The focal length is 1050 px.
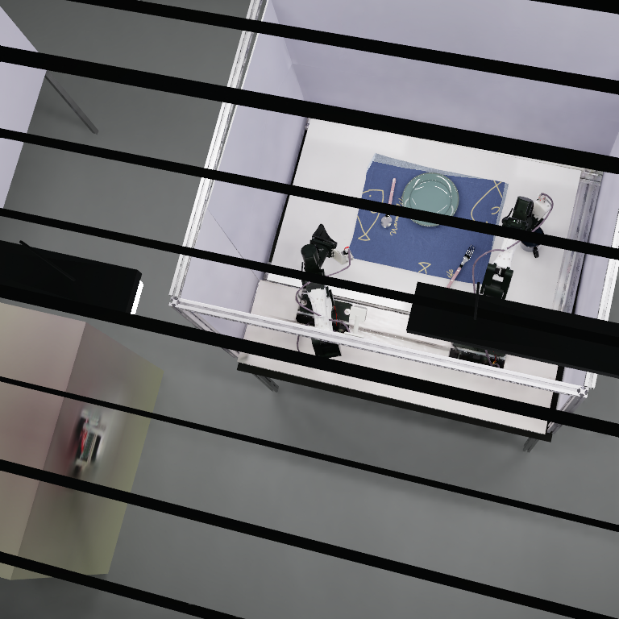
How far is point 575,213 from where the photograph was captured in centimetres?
408.2

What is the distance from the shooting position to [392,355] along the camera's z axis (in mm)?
3093

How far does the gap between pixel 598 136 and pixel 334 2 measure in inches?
45.81

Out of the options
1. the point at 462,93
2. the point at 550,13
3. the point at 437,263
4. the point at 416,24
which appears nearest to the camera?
the point at 550,13

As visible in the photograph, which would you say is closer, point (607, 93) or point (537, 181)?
point (607, 93)

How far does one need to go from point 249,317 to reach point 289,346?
928mm

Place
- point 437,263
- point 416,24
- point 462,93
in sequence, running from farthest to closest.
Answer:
point 437,263 > point 462,93 > point 416,24

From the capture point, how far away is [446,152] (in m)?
4.192

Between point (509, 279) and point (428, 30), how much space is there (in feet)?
2.880

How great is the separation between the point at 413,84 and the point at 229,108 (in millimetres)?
835

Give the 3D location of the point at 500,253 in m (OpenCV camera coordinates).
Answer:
(0.661, -0.194, 3.655)

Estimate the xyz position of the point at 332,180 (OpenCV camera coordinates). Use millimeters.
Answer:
(92, -516, 4229)

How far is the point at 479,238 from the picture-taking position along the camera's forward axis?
13.434 feet

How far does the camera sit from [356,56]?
3719 mm

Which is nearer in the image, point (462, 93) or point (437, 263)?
point (462, 93)

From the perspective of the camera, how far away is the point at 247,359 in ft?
13.473

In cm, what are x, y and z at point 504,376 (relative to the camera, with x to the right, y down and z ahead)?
(56.3, 19.4, 303.5)

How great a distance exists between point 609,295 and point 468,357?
109.6cm

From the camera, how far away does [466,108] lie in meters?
3.930

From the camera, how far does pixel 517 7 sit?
10.217ft

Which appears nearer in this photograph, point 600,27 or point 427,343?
point 600,27

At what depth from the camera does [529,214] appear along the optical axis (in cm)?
382.4

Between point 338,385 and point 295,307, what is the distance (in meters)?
0.356
